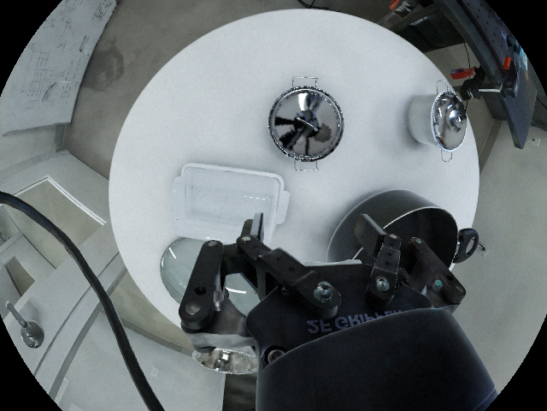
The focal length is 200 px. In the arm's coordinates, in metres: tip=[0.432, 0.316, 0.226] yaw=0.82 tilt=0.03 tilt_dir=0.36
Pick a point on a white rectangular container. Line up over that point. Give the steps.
White rectangular container: pixel (282, 195)
Going straight down, the gripper lands at: (291, 173)
Gap right in the picture ≈ -0.014 m
Gap up in the picture ≈ -0.029 m
Picture right, in the arm's axes = (cos(yaw), sin(yaw)) = (cos(0.82), sin(0.82)) = (0.682, 0.731)
Picture up, in the arm's axes = (-sin(yaw), cos(yaw)) = (-0.731, 0.682)
Move = gap right × picture right + gap up × picture up = -0.014 × (0.682, 0.731) + (-0.029) × (-0.731, 0.682) = (0.012, -0.030) m
Target = tip + move = (0.432, 0.316) + (0.012, -0.030) = (0.444, 0.286) m
Length of the move = √(0.012² + (-0.030)²) = 0.032 m
Lined up before moving (within 0.02 m)? 0.032 ≥ 0.02, so no
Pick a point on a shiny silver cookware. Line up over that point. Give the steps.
Shiny silver cookware: pixel (291, 130)
Going straight down, the gripper lands at: (291, 173)
Gap right in the picture ≈ -0.008 m
Gap up in the picture ≈ 0.067 m
Picture right, in the arm's axes = (cos(yaw), sin(yaw)) = (cos(0.82), sin(0.82)) = (0.682, 0.731)
Picture up, in the arm's axes = (-sin(yaw), cos(yaw)) = (-0.731, 0.682)
Move = gap right × picture right + gap up × picture up = -0.008 × (0.682, 0.731) + 0.067 × (-0.731, 0.682) = (-0.054, 0.040) m
Target = tip + move = (0.432, 0.316) + (-0.054, 0.040) = (0.378, 0.356) m
Length of the move = √((-0.054)² + 0.040²) = 0.067 m
Lined up before moving (within 0.02 m)? 0.067 ≥ 0.02, so no
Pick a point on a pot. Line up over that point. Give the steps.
Pot: pixel (423, 106)
Going straight down, the gripper lands at: (291, 173)
Gap right in the picture ≈ 0.196 m
Gap up in the picture ≈ 0.129 m
Picture right, in the arm's axes = (cos(yaw), sin(yaw)) = (cos(0.82), sin(0.82)) = (0.682, 0.731)
Picture up, in the arm's axes = (-sin(yaw), cos(yaw)) = (-0.731, 0.682)
Move = gap right × picture right + gap up × picture up = 0.196 × (0.682, 0.731) + 0.129 × (-0.731, 0.682) = (0.039, 0.231) m
Target = tip + move = (0.432, 0.316) + (0.039, 0.231) = (0.471, 0.547) m
Length of the move = √(0.039² + 0.231²) = 0.234 m
Lined up before moving (within 0.02 m)? 0.234 ≥ 0.02, so no
